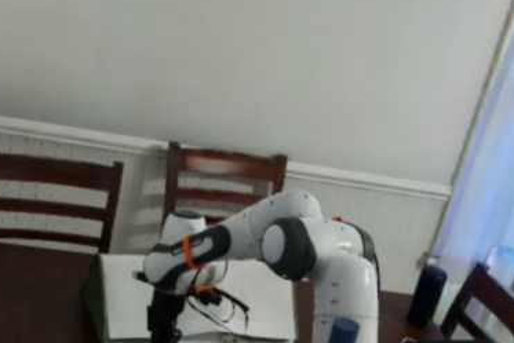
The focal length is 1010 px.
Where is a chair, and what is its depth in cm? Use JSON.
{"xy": [43, 172], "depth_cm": 308.8}
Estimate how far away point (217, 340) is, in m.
2.639
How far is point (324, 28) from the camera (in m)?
3.351
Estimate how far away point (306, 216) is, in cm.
181.5
